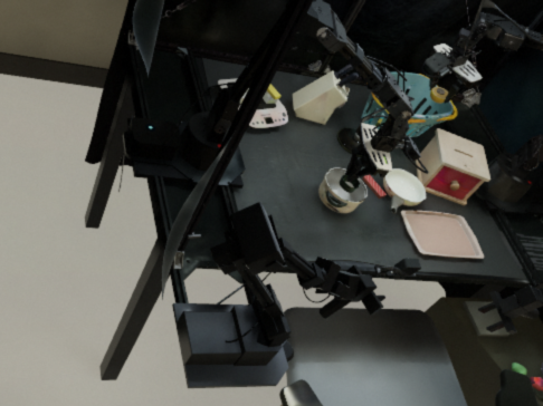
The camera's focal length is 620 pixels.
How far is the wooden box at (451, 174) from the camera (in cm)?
176.3
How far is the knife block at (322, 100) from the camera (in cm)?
167.8
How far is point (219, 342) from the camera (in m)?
1.15
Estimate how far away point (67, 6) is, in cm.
243.5
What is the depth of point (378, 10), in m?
1.79
